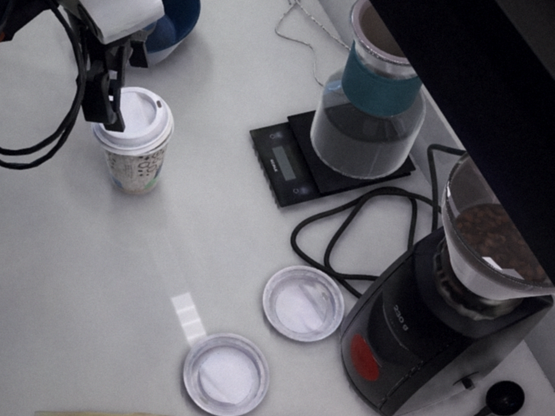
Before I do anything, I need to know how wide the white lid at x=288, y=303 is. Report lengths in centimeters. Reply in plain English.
It measures about 9.2 cm.
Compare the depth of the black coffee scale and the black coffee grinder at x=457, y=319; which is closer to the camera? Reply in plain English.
The black coffee grinder is closer.
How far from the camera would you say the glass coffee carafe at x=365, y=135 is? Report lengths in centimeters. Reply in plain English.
Depth: 100.0 cm.
